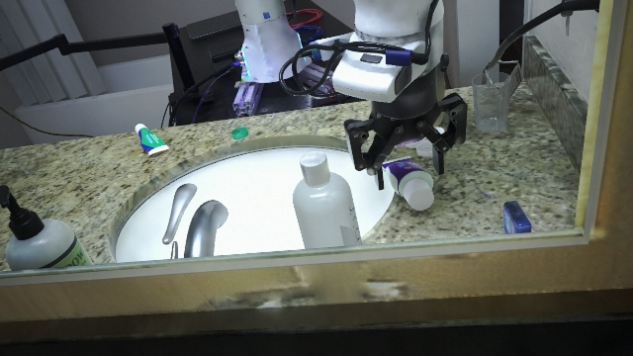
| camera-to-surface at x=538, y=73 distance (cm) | 74 |
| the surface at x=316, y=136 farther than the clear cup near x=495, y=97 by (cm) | 15 |
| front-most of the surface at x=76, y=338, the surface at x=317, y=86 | surface at x=76, y=338 |
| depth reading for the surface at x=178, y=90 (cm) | 147 |
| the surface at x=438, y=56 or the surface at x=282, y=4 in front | surface at x=438, y=56 |
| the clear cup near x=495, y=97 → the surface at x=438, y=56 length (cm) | 23 |
